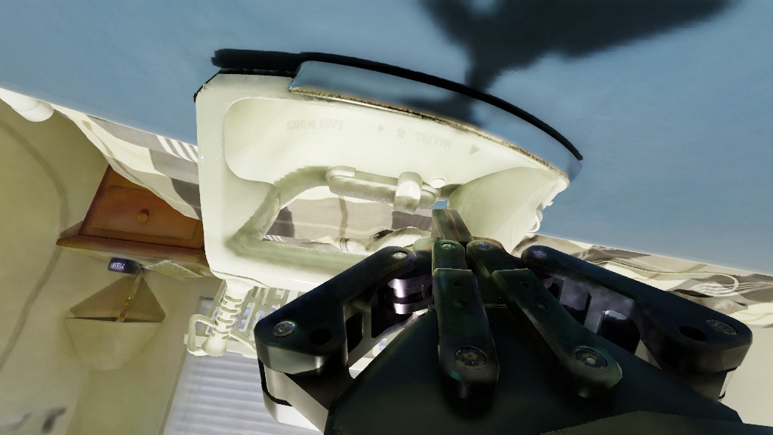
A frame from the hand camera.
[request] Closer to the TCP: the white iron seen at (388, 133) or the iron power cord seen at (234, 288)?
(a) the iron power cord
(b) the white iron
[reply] b
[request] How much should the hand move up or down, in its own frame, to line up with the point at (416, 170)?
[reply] 1.5 centimetres up
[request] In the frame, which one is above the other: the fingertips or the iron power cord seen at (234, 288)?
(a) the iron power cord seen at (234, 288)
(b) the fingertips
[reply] b
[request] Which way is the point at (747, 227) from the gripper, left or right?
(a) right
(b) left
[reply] a
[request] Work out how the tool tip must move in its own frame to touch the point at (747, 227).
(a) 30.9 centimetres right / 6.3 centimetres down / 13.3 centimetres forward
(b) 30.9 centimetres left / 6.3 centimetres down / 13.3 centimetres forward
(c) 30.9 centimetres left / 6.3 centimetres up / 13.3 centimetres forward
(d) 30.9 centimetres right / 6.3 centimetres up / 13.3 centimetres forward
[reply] a
